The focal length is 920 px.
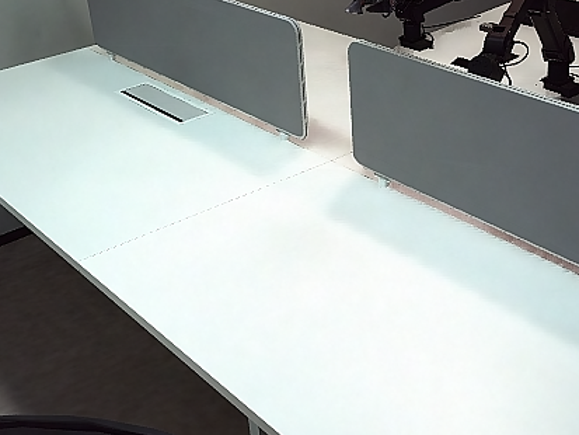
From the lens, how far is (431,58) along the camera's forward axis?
2.984 m

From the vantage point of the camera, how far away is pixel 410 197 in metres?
2.128

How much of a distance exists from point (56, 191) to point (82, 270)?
0.395 metres

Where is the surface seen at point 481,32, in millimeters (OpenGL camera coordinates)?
(656, 630, -3138)

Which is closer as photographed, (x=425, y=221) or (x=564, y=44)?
(x=425, y=221)

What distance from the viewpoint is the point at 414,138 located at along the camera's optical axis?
2.029m

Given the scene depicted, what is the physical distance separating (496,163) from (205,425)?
1237mm

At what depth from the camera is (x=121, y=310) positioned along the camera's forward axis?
10.465 feet

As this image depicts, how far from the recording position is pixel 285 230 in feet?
6.672

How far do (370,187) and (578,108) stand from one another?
0.645m

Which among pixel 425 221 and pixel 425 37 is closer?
pixel 425 221

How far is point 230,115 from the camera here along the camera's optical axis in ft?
8.735

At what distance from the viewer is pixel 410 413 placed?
1.469 metres

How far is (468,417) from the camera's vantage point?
4.751 ft

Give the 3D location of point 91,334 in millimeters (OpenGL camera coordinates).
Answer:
(-656, -389, -3077)

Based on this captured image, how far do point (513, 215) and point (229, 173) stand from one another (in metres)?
0.769

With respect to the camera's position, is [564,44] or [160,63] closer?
[564,44]

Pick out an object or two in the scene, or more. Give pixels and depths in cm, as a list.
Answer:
- cable hatch lid (160, 97): 284.1 cm
